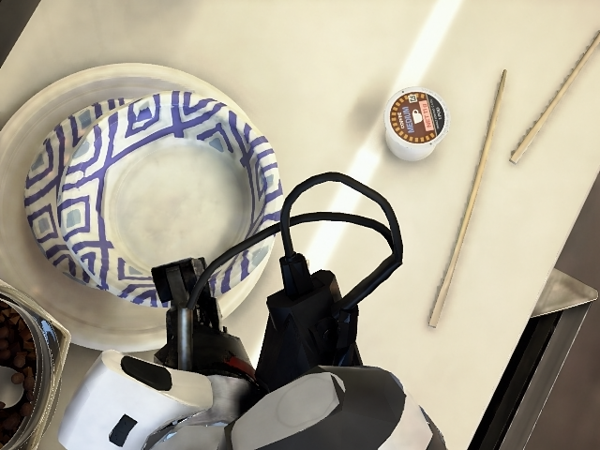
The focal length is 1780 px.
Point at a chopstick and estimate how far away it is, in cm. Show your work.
Position in the image: (471, 205)
Edges: (432, 327), (505, 81)
Span in pixels = sqrt((505 - 432)^2 + (327 - 81)^2) = 257 px
True span ≈ 20.6 cm
Distance = focal length * true span / span in pixels = 1780 * 20.6 / 257 = 142.7 cm
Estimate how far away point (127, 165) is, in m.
1.253
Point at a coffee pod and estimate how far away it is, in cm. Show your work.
Position in the image: (419, 114)
Edges: (389, 147), (440, 95)
Span in pixels = sqrt((440 - 389)^2 + (147 - 95)^2) = 73 px
True span ≈ 5.8 cm
Distance = focal length * true span / span in pixels = 1780 * 5.8 / 73 = 141.4 cm
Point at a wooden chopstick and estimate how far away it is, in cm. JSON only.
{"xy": [547, 112], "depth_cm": 138.3}
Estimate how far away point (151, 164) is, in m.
1.255
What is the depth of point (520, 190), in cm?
137.0
